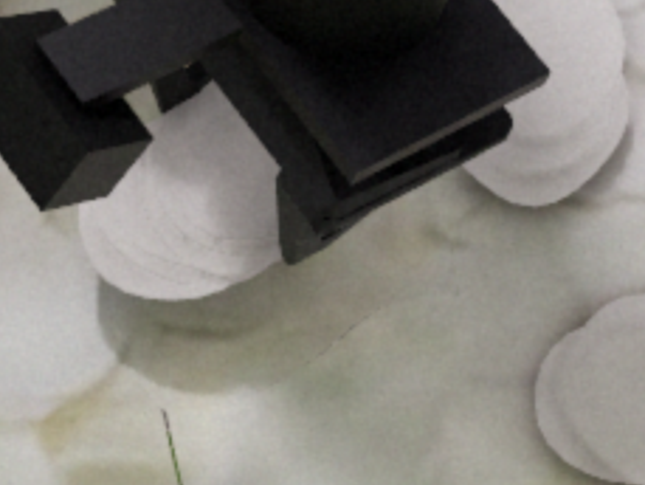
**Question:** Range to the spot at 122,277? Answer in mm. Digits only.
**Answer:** 788

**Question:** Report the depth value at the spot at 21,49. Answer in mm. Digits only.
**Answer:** 665

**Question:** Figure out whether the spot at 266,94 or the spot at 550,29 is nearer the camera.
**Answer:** spot at 266,94

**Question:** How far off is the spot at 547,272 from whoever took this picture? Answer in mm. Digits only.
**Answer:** 841

